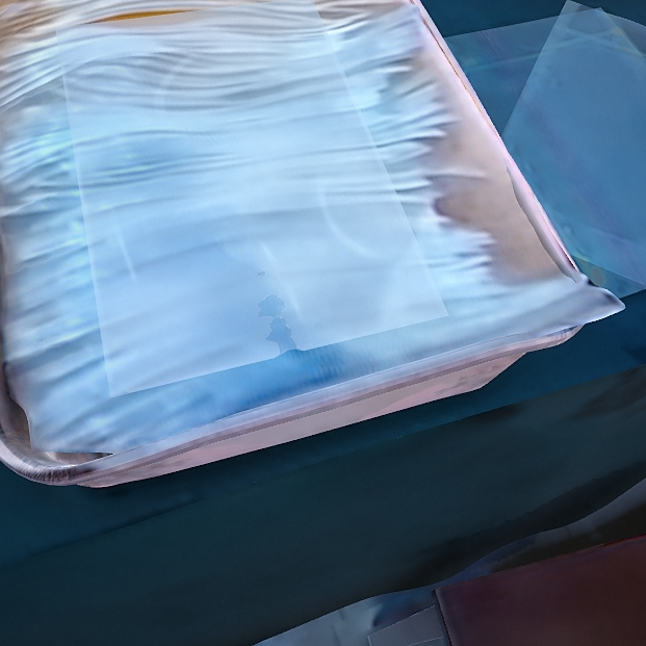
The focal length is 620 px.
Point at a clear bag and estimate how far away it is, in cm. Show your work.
Position in the image: (273, 203)
Edge pixels: (82, 213), (374, 142)
Apparent span = sqrt((374 - 82)**2 + (213 - 142)**2) = 301 px
Physical span ~ 11.8 cm
Distance from the camera = focal length * physical span / apparent span = 620 * 11.8 / 301 = 24.3 cm
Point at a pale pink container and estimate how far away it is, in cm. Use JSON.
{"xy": [73, 468], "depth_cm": 18.9}
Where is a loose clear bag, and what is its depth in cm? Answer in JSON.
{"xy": [583, 120], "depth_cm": 39.0}
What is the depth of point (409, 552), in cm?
57.1
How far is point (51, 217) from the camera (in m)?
0.242
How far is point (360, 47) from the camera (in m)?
0.298
